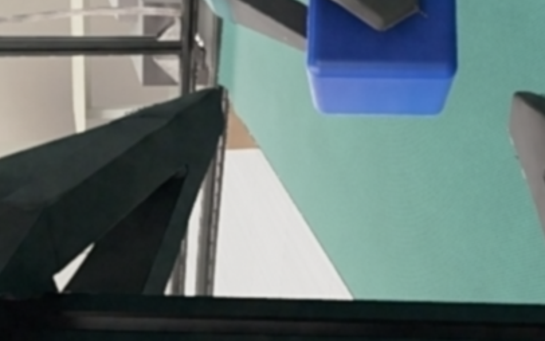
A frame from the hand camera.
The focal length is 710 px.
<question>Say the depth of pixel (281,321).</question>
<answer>About 9.5 cm</answer>
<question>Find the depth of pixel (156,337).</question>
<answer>About 9.3 cm</answer>
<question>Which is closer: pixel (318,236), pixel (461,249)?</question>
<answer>Pixel (461,249)</answer>
